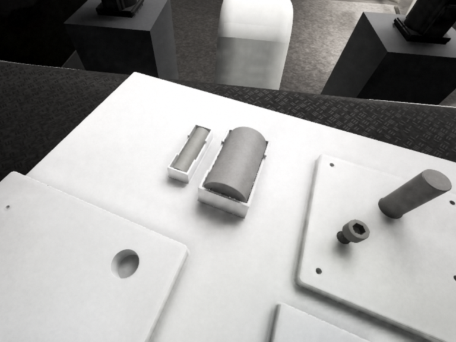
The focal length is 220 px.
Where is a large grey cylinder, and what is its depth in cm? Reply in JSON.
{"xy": [232, 168], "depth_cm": 15.4}
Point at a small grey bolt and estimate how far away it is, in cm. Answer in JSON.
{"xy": [359, 228], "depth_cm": 14.3}
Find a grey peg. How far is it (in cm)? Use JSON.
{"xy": [433, 180], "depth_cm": 13.4}
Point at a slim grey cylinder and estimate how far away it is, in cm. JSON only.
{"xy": [187, 160], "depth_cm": 18.1}
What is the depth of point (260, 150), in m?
0.17
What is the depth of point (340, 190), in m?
0.17
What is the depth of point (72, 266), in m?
0.14
